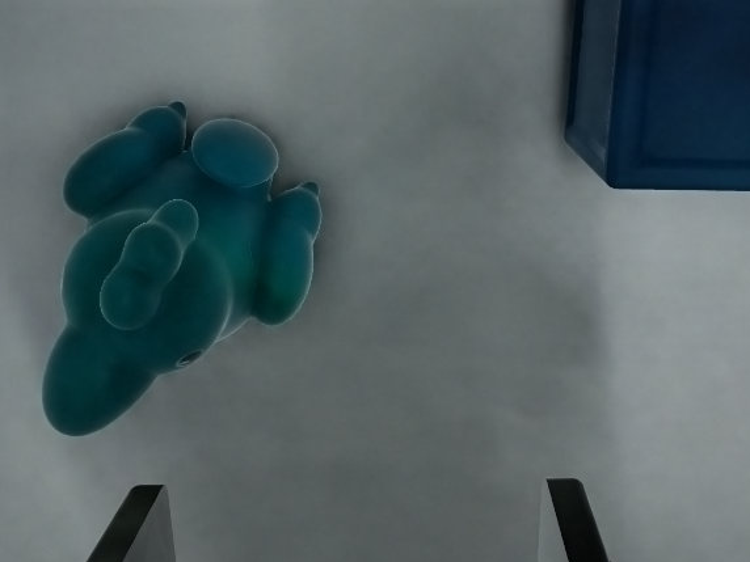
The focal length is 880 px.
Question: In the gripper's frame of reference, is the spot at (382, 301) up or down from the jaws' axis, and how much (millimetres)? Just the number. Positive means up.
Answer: 12

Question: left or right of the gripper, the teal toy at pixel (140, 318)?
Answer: left

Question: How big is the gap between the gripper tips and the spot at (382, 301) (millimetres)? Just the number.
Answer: 84

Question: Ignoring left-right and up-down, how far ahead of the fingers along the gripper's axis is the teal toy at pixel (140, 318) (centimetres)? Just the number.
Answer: 1.2

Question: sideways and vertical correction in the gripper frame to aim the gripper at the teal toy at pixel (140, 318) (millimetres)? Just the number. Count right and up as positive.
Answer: -41, 34

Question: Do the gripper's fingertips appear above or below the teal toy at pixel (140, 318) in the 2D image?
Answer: below

